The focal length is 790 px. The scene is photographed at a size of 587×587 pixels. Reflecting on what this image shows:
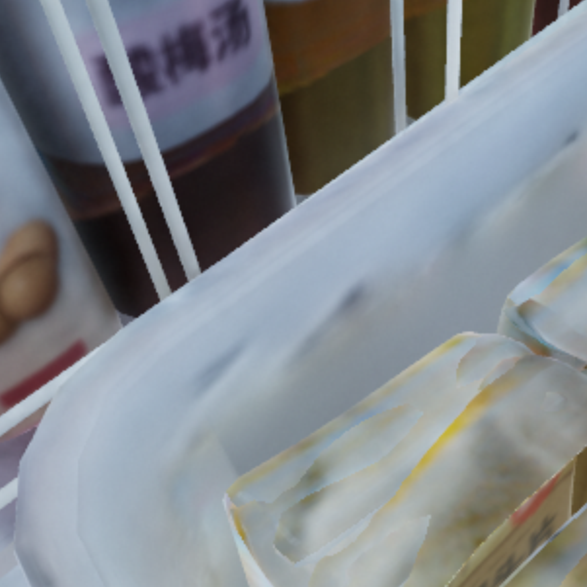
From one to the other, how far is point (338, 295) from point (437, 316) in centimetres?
3.1

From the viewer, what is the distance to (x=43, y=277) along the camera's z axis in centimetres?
19.0

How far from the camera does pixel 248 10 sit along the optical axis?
190 mm

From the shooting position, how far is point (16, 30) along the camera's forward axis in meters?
0.170

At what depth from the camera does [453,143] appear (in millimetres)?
139

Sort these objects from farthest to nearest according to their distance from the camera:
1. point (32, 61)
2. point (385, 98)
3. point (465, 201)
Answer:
point (385, 98) → point (32, 61) → point (465, 201)

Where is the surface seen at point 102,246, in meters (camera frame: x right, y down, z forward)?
(-0.047, -0.011, 0.211)

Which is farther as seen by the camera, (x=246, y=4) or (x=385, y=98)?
(x=385, y=98)

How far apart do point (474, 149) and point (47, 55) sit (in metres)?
0.086

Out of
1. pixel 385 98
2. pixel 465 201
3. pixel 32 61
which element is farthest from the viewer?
pixel 385 98

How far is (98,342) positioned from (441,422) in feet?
0.394

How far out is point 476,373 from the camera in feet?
0.394

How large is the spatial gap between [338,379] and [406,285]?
0.070ft

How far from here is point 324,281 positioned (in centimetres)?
13.1

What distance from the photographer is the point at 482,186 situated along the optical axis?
149 mm

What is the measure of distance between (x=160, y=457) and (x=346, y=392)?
0.132 feet

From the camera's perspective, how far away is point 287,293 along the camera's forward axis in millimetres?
127

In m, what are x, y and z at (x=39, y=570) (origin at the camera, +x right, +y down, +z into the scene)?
(-0.029, 0.032, 0.093)

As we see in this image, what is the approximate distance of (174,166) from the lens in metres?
0.195

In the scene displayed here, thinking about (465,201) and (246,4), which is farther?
(246,4)

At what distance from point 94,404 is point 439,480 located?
0.156ft

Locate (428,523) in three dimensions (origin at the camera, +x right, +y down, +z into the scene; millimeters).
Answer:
(18, 31, 104)
